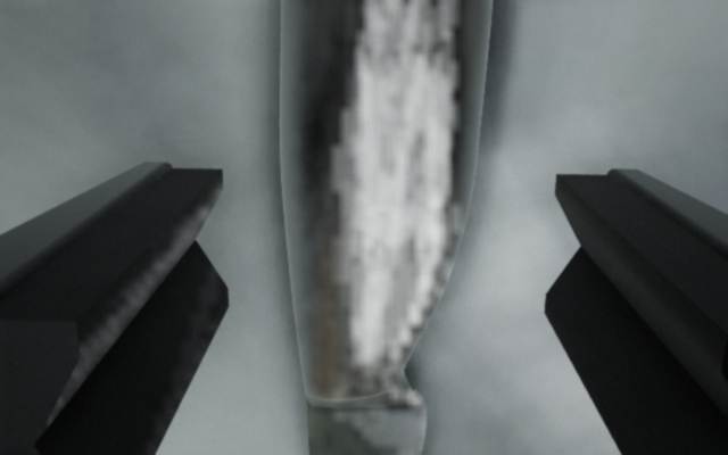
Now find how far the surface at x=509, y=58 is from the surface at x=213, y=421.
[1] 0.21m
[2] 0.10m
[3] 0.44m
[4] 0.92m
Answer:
2
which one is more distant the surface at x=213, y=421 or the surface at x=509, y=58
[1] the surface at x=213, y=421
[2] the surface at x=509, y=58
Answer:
1
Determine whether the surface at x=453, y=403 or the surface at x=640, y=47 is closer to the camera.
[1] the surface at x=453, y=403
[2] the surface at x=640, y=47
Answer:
2
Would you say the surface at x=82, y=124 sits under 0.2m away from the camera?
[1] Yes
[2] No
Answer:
1
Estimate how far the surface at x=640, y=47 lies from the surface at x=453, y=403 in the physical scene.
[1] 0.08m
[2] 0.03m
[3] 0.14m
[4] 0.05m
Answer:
1
